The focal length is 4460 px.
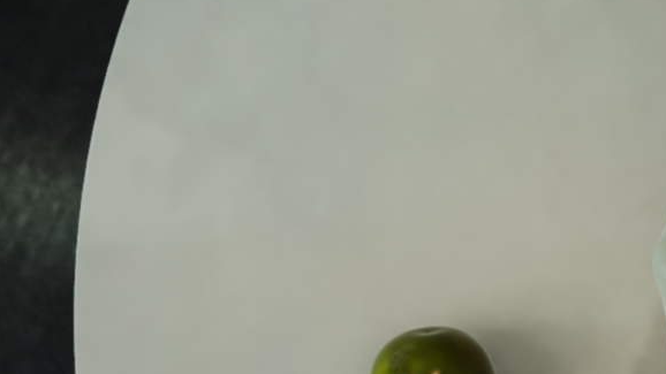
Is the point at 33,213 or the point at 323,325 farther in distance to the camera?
the point at 33,213

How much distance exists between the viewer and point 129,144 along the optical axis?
88.35 inches

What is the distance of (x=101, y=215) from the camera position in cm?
223.5

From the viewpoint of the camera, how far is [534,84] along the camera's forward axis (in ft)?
7.37

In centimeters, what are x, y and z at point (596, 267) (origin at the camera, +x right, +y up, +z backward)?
(13.1, -4.0, -222.3)

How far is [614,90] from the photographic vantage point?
224.6 cm

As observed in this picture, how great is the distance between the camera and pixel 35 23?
3.06 metres

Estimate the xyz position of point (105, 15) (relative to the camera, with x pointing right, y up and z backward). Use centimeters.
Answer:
(-15.6, 11.8, -306.4)

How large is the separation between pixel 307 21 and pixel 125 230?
142mm

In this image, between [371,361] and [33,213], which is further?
[33,213]

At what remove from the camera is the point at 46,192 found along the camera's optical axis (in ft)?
9.95

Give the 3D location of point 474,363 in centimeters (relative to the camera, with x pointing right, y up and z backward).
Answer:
(6.8, -8.5, -215.7)

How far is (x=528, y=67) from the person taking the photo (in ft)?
7.38

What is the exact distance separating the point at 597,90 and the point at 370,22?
0.394 feet

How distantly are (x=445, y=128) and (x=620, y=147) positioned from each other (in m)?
0.09

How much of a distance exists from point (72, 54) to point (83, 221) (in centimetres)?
83.2

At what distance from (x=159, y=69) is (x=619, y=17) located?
0.768 feet

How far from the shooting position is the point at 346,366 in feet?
7.26

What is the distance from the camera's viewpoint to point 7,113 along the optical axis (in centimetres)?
304.8

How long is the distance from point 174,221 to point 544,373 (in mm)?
200

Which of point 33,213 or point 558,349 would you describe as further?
point 33,213
